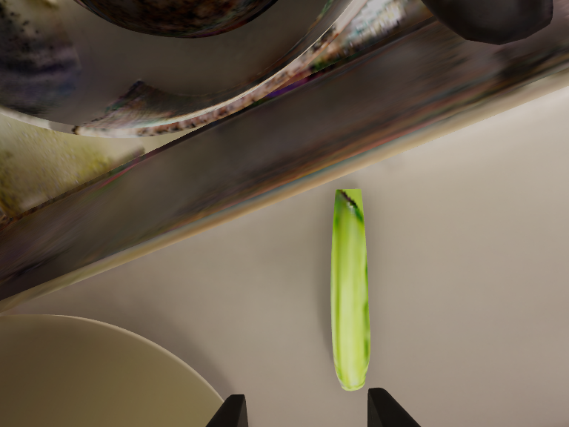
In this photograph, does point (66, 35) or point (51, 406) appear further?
point (66, 35)

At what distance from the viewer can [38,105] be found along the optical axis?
0.277m

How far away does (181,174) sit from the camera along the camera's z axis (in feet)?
0.899

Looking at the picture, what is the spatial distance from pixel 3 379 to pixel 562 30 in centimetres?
19.7

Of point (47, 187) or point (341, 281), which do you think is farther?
point (47, 187)

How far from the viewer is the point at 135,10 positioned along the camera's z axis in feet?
0.871

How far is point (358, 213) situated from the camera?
140 millimetres

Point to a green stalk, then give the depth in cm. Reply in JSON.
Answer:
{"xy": [351, 351], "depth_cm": 14.5}

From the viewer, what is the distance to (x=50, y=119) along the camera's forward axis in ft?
0.869

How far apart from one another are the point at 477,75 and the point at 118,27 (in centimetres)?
22.5

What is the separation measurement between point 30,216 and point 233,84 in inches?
8.01

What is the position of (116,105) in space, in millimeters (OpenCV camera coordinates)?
(-89, -57, 291)

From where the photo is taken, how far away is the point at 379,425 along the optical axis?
0.090 m

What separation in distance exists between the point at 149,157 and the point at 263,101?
8.8 cm

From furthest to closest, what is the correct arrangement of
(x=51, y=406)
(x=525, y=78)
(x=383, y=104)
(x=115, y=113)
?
(x=115, y=113) → (x=383, y=104) → (x=525, y=78) → (x=51, y=406)

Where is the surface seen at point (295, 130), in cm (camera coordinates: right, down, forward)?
(0.5, -3.6, 24.0)

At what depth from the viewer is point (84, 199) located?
1.148ft

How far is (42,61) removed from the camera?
0.309 metres
